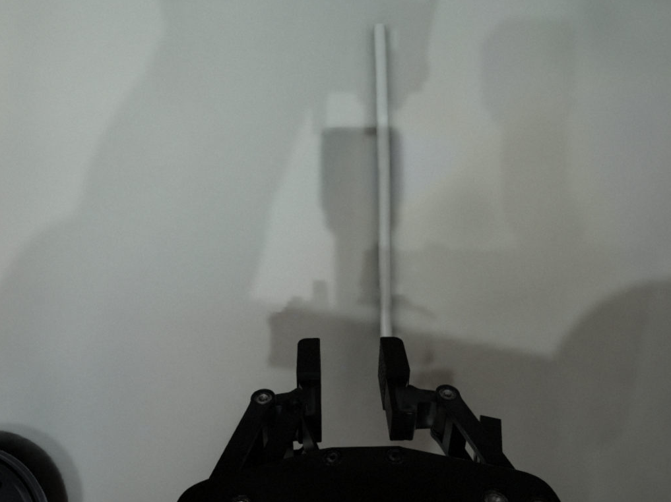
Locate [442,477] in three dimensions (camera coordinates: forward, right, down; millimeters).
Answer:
(115, 26, 56)

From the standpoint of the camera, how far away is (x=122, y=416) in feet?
0.884

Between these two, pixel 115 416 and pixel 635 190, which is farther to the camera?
pixel 635 190

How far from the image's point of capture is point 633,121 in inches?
11.50

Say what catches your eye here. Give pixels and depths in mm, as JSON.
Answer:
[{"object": "white straw", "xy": [383, 103], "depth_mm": 278}]

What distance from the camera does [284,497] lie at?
4.35 inches

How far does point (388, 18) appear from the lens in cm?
28.9

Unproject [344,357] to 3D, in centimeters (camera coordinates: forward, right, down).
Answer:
(27.7, 0.5, 6.3)

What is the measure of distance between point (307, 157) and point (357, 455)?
0.642 ft

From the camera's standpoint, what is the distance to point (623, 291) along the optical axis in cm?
28.6

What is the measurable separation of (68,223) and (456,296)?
233 millimetres

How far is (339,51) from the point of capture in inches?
11.26

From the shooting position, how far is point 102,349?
271 mm

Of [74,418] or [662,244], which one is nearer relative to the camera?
[74,418]

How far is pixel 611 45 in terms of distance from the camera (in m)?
0.294

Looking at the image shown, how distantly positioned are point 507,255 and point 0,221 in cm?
29.9

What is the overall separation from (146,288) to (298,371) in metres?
0.156

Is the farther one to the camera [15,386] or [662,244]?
[662,244]
